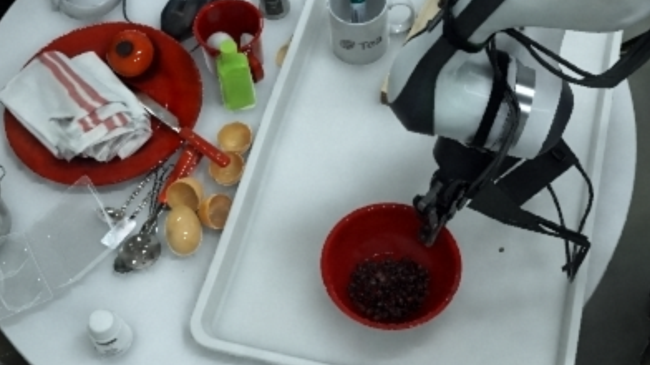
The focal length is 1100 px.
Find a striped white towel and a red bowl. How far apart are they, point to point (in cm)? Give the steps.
Striped white towel: at (82, 115), depth ≈ 137.1 cm
Red bowl: at (360, 233), depth ≈ 132.1 cm
Difference in the image plane ≈ 37.9 cm
Depth difference = 137.1 - 132.1 = 5.0 cm
Distance = sqrt(difference in the image plane^2 + depth difference^2) = sqrt(37.9^2 + 5.0^2) = 38.2 cm
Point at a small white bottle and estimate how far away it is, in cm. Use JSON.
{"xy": [116, 335], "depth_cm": 125.5}
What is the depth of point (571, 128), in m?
1.481
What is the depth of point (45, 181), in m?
1.414
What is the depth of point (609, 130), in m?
1.488
